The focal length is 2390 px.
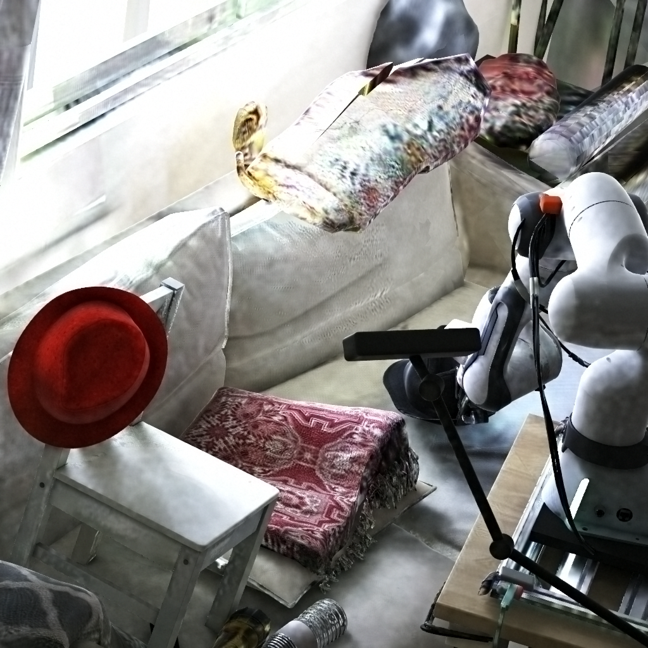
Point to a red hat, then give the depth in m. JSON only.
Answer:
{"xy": [63, 368], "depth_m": 3.481}

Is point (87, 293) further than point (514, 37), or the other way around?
point (514, 37)

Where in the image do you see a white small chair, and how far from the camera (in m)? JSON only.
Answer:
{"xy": [149, 486], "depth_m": 3.638}

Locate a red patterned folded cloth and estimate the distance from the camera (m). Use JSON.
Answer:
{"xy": [313, 469], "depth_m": 4.078}

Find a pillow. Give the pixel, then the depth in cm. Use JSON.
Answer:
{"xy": [273, 569], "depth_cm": 387.4}

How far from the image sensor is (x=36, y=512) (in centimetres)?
363.2

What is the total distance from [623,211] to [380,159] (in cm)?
107.0

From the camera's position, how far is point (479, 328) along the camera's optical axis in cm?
404.5

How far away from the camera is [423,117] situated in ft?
15.32

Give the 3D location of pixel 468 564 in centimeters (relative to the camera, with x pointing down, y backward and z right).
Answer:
(35.0, -348.2, 21.1)

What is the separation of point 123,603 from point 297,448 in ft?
1.93

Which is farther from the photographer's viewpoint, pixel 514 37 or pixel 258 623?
pixel 514 37

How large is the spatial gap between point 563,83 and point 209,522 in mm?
2433

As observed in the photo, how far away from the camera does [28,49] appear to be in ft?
12.62

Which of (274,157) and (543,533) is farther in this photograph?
(274,157)

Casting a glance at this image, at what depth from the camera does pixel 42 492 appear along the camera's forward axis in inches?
142.52

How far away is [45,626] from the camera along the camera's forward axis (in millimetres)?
3314

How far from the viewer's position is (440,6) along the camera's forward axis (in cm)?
513.7

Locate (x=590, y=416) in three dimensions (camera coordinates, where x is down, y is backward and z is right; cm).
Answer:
(13.4, -346.0, 38.6)

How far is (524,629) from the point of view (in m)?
3.36

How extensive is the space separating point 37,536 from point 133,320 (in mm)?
371
